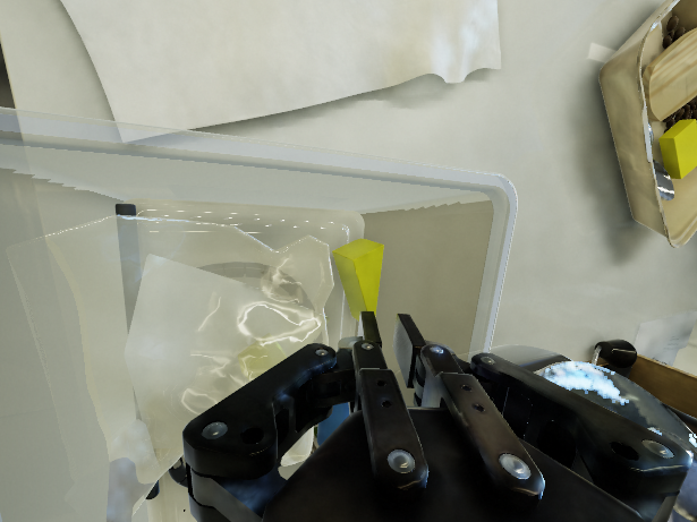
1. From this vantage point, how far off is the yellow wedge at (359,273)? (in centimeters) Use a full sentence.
Measured from the camera, the yellow wedge at (359,273) is 20.2 centimeters away.
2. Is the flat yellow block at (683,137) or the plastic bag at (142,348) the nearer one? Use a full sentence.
For the flat yellow block at (683,137) versus the plastic bag at (142,348), closer to the camera is the plastic bag.
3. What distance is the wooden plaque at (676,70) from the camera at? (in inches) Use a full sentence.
The distance from the camera to the wooden plaque at (676,70) is 12.7 inches.
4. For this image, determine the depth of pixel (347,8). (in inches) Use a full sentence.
Pixel (347,8) is at a depth of 7.7 inches.
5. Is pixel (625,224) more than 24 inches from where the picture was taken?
No
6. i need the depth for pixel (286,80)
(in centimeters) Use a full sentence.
Pixel (286,80) lies at roughly 18.6 centimeters from the camera.
